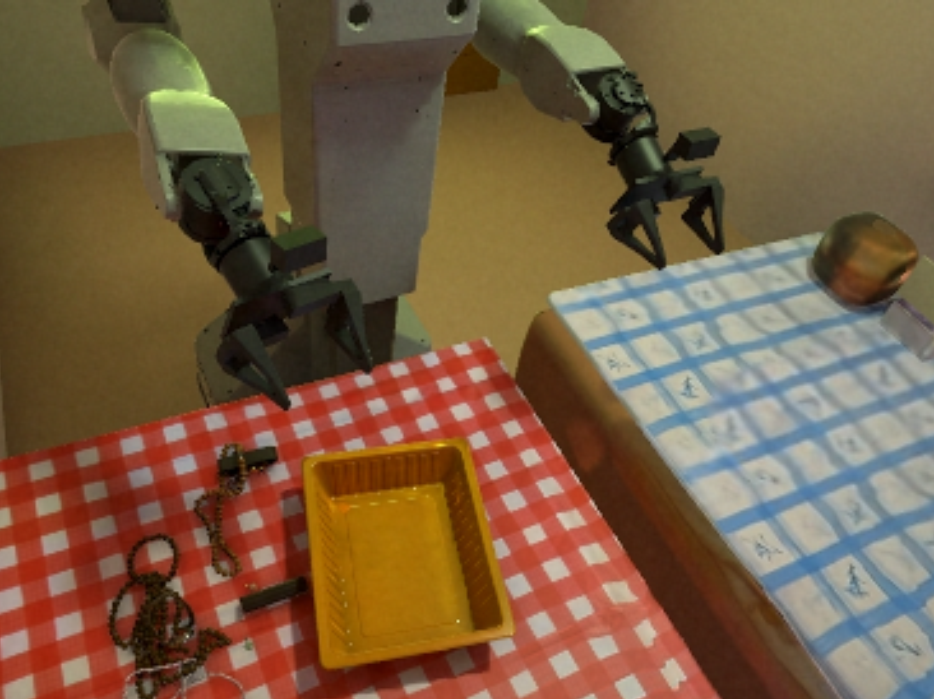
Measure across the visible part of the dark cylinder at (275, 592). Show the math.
True span ≈ 7.4 cm
Edge pixels: (239, 606), (305, 582)
Span in pixels = √((305 - 239)² + (606 - 582)²) = 70 px
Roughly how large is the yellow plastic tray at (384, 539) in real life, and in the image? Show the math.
True span ≈ 20.2 cm
Edge pixels: (311, 564), (489, 534)
Span in pixels = √((489 - 311)² + (564 - 534)²) = 181 px
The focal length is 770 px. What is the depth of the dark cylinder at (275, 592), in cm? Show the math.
Distance = focal length · true span / span in pixels = 770 · 7.4 / 70 = 81.4 cm
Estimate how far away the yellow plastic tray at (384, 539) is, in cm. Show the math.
Distance = focal length · true span / span in pixels = 770 · 20.2 / 181 = 85.9 cm
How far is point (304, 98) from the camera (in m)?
0.977
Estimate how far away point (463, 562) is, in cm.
91.3
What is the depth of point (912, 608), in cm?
123.6
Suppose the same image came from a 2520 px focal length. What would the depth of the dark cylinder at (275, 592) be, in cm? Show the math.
Distance = focal length · true span / span in pixels = 2520 · 7.4 / 70 = 266.4 cm
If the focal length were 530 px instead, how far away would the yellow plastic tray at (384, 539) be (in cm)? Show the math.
Distance = focal length · true span / span in pixels = 530 · 20.2 / 181 = 59.1 cm
